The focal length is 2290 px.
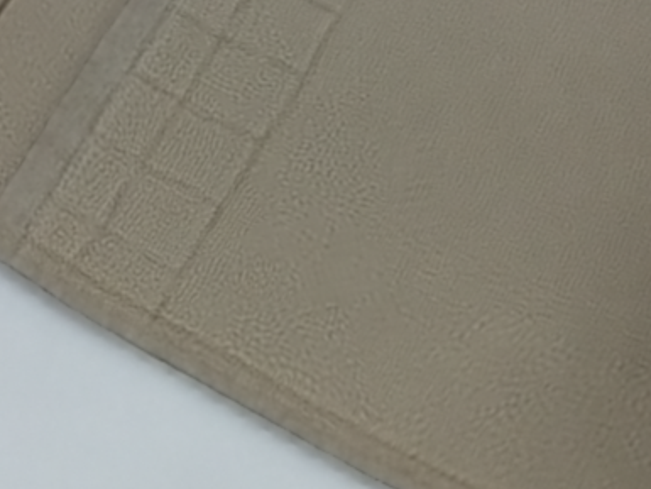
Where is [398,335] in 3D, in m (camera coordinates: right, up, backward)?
(0.026, -0.033, -0.823)

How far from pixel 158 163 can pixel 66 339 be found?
0.240 feet

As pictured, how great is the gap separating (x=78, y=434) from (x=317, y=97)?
15.3 centimetres

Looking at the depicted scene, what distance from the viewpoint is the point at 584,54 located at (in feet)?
2.795

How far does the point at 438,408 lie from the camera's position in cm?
81.5

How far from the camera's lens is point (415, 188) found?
0.839 metres

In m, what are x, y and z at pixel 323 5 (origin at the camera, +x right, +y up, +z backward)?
(-0.001, 0.089, -0.862)

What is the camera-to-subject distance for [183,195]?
2.760 feet

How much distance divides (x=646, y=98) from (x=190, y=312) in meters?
0.186

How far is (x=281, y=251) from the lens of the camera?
0.834 metres

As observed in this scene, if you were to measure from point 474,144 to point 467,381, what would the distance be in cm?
9.0

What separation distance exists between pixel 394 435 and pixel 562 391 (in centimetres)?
6.2

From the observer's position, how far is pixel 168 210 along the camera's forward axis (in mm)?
840

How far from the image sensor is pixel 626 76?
848 millimetres

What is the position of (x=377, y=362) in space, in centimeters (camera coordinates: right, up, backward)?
(1.9, -4.2, -82.0)

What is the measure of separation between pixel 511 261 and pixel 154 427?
142mm

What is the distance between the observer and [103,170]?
84.6 cm

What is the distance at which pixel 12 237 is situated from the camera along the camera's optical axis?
2.754ft
